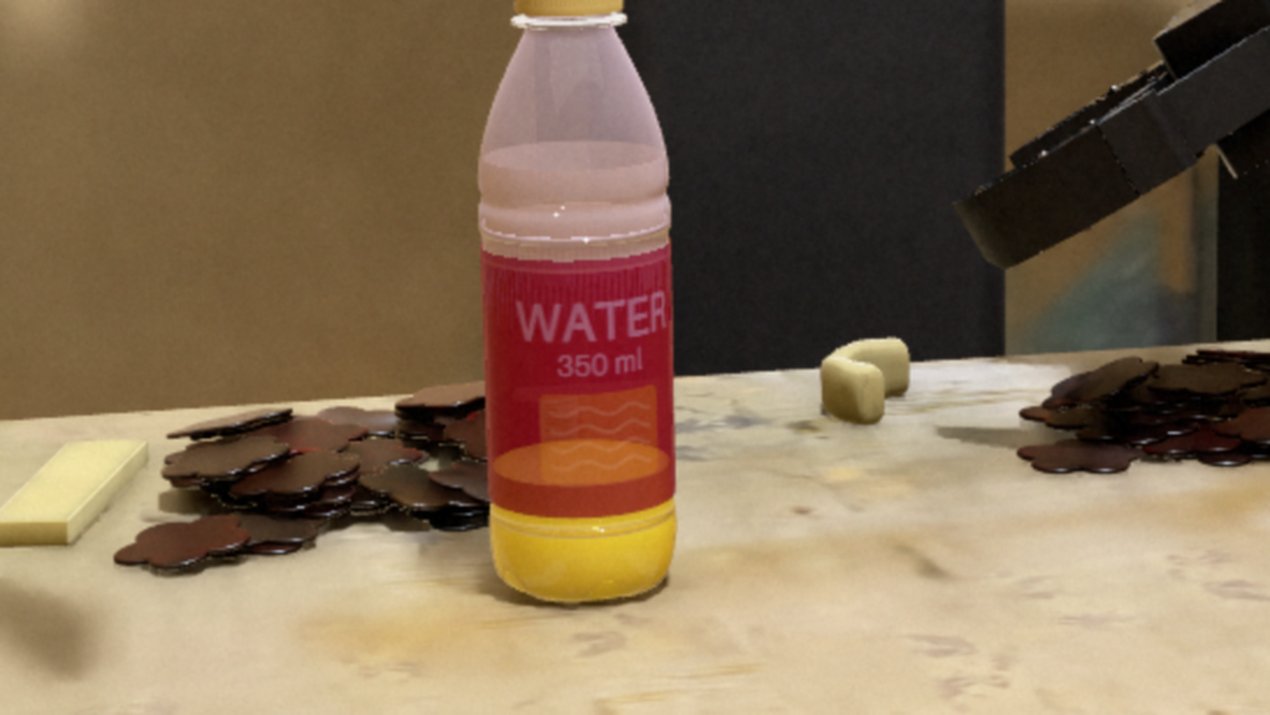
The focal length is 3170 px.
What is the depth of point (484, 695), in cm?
83.2
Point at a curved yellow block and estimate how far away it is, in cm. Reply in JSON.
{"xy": [864, 384], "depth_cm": 109.1}
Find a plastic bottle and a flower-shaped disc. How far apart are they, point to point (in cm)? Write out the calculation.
Plastic bottle: pixel (588, 321), depth ≈ 88.1 cm
Flower-shaped disc: pixel (409, 495), depth ≈ 98.4 cm
Difference in the image plane ≈ 8.1 cm
Depth difference = 98.4 - 88.1 = 10.3 cm
Straight-line distance = sqrt(difference in the image plane^2 + depth difference^2) = sqrt(8.1^2 + 10.3^2) = 13.1 cm
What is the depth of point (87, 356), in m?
1.671
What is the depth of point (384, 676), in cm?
84.8
